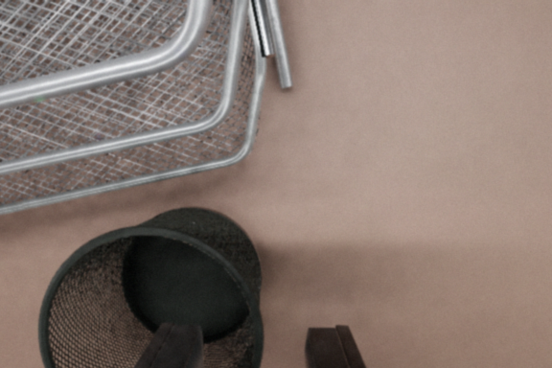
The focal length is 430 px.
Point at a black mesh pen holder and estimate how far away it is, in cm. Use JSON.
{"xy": [168, 284], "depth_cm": 26.3}
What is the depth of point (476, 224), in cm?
25.6
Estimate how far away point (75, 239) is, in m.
0.264
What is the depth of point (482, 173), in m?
0.252
